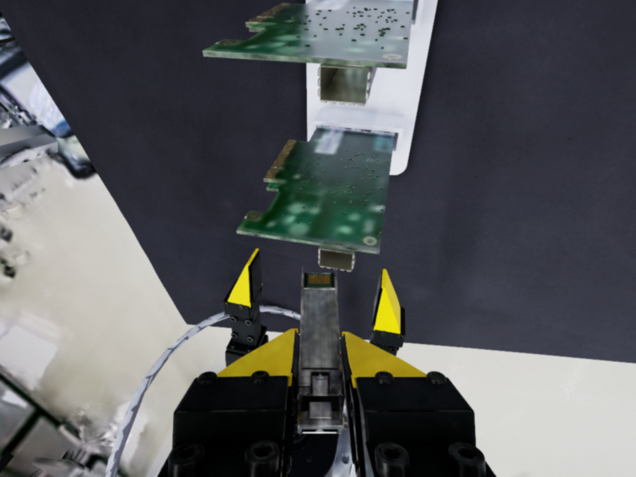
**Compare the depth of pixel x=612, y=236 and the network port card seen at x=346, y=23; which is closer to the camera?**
network port card seen at x=346, y=23

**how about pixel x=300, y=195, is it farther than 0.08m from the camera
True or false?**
True.

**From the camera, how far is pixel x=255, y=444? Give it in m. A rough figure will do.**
0.06

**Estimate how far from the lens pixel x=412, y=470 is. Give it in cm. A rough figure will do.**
6

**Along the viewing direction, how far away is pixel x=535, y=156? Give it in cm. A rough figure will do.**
26

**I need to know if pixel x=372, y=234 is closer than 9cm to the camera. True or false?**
False.

